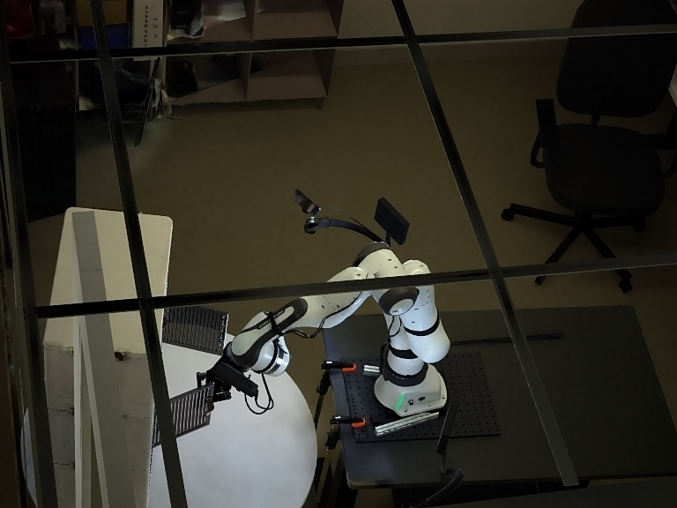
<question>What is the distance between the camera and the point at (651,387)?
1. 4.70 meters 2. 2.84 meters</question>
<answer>1</answer>
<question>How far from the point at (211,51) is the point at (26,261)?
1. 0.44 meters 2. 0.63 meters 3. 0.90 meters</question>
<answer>2</answer>
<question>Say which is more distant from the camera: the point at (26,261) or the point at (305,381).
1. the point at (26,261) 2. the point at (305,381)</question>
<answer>2</answer>
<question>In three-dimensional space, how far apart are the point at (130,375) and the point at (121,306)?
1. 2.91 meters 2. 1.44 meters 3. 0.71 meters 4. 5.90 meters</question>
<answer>2</answer>
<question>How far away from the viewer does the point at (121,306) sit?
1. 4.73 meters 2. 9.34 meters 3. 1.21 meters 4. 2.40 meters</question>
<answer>4</answer>
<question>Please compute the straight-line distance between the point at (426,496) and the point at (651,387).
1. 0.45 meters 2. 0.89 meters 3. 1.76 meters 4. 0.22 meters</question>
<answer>2</answer>
